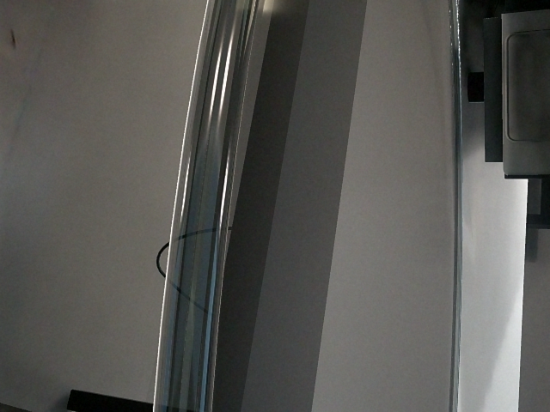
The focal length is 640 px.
Input: What distance separates the spot at x=497, y=173 from the camera? No need to be exact. Write numbers in words.
Output: Twenty-five inches
Input: Which one's further back, the spot at x=522, y=84 or the spot at x=75, y=117?
Output: The spot at x=75, y=117
Input: Could you check if the spot at x=53, y=311 is closer to the camera than 100 inches?
Output: Yes
